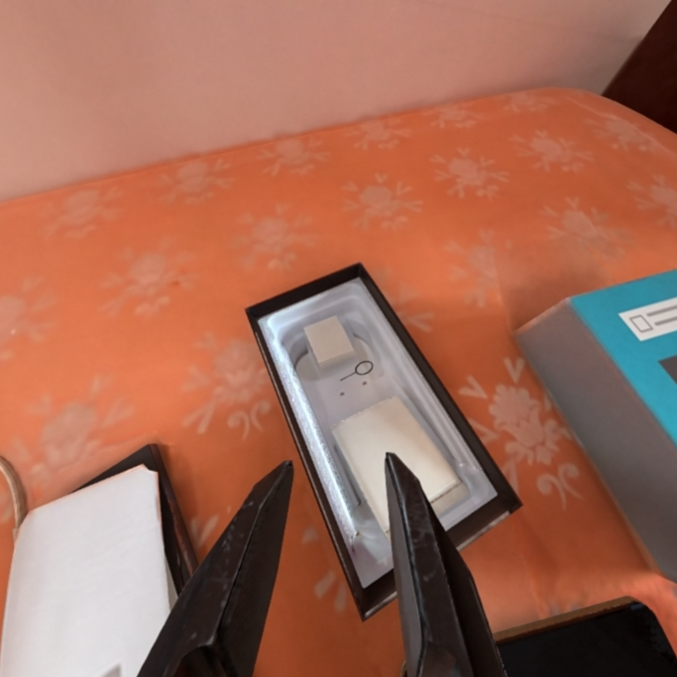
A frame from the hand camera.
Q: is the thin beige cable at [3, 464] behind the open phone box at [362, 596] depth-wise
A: yes
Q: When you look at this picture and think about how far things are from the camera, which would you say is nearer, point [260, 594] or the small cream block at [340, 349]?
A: point [260, 594]
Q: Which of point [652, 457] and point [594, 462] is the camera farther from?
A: point [594, 462]
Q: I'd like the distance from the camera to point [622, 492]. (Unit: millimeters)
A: 145 mm
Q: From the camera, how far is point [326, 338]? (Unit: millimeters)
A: 173 mm
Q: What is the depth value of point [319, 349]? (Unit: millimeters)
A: 170 mm
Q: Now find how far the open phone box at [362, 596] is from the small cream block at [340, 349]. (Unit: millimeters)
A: 132 mm
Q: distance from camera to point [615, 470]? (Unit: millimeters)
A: 147 mm
